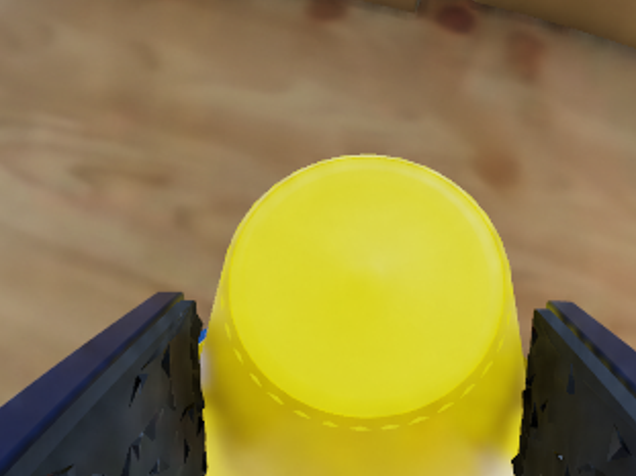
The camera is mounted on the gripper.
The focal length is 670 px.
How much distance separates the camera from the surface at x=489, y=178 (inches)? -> Approximately 11 in
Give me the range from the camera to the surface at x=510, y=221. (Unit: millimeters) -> Approximately 260 mm
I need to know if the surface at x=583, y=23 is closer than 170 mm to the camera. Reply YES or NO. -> NO
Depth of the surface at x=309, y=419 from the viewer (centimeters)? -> Approximately 6 cm
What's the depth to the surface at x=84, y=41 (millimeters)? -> Approximately 312 mm
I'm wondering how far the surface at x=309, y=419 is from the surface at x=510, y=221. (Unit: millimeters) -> Approximately 220 mm
